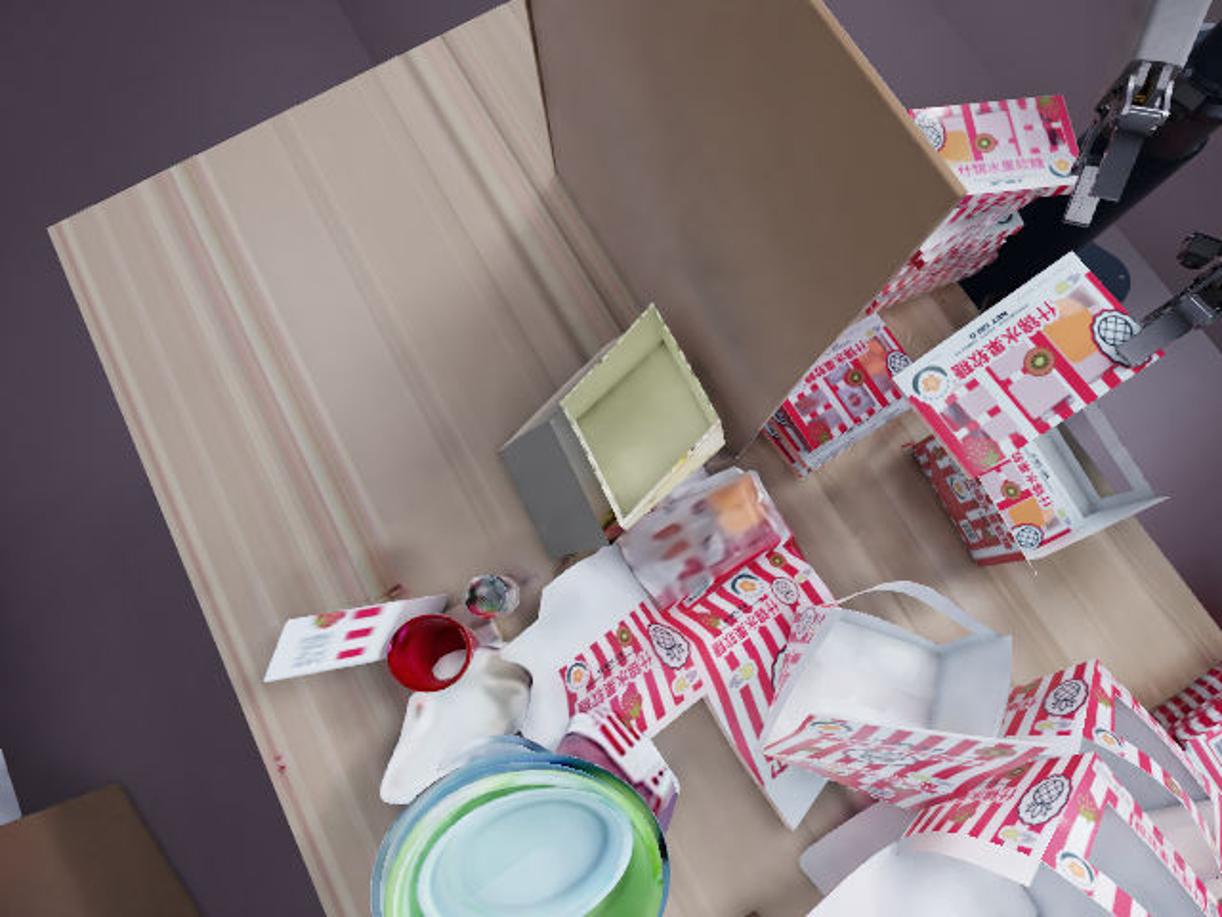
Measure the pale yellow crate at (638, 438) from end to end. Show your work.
Physical size ≈ 19.5 cm
Opposite edges: (604, 355), (677, 485)
Size in the image = sqrt((677 - 604)^2 + (485 - 355)^2) = 149 px
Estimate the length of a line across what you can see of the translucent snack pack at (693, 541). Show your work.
Physical size ≈ 23.2 cm
Opposite edges: (634, 576), (769, 498)
Size in the image = sqrt((769 - 634)^2 + (576 - 498)^2) = 156 px
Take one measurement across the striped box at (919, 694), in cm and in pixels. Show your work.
Physical size ≈ 26.1 cm
Opposite edges: (880, 799), (954, 604)
Size in the image = sqrt((954 - 880)^2 + (799 - 604)^2) = 209 px
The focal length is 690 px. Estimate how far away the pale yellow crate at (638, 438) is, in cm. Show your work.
Depth = focal length * physical size / size in the image = 690 * 19.5 / 149 = 90.3 cm
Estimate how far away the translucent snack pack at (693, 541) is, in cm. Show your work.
Depth = focal length * physical size / size in the image = 690 * 23.2 / 156 = 102.6 cm
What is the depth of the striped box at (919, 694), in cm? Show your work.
Depth = focal length * physical size / size in the image = 690 * 26.1 / 209 = 86.2 cm
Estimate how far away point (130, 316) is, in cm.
119.7
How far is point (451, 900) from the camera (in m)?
0.749
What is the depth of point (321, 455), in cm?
112.8
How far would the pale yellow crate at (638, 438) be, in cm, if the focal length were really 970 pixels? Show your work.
Depth = focal length * physical size / size in the image = 970 * 19.5 / 149 = 126.9 cm
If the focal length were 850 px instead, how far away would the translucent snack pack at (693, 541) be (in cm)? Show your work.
Depth = focal length * physical size / size in the image = 850 * 23.2 / 156 = 126.4 cm
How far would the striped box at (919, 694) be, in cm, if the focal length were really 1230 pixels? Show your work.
Depth = focal length * physical size / size in the image = 1230 * 26.1 / 209 = 153.6 cm
